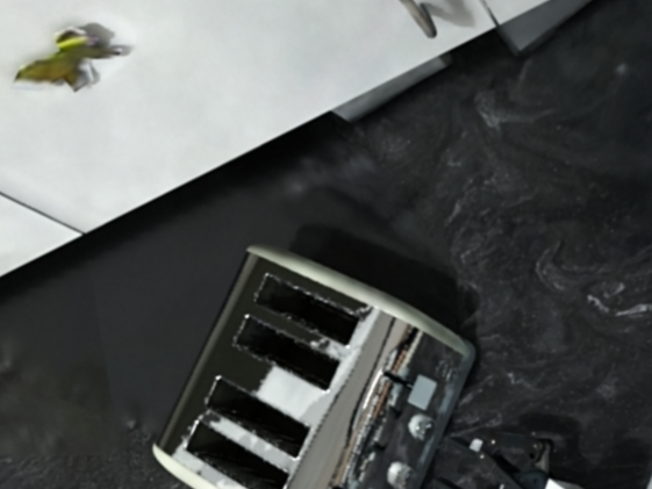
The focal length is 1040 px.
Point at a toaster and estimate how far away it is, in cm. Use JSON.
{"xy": [273, 441], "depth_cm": 106.9}
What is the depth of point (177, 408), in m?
1.136
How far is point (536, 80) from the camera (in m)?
1.271
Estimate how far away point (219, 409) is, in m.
1.114
